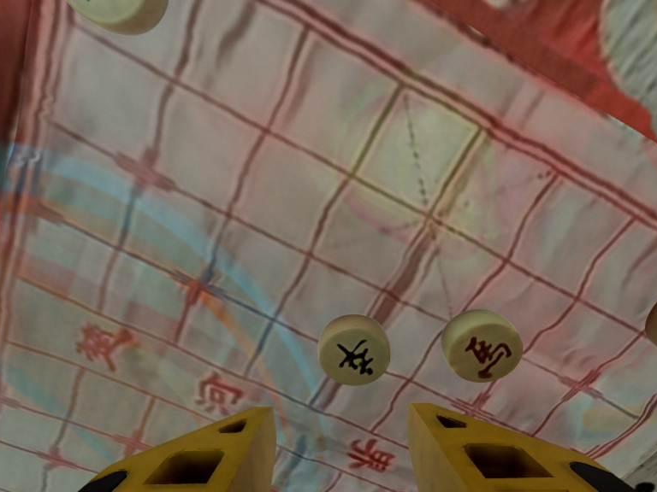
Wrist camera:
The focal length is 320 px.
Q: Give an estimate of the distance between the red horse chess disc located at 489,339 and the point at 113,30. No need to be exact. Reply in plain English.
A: Somewhere around 14 centimeters.
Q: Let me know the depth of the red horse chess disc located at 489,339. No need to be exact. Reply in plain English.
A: Approximately 11 centimeters.
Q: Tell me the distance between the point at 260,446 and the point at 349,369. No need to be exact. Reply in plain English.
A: Around 5 centimeters, point to point.
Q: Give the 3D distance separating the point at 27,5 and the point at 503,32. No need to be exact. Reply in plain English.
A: My estimate is 13 centimeters.
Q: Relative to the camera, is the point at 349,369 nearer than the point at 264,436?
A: no
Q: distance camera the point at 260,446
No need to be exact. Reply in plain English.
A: The depth is 7 centimeters.
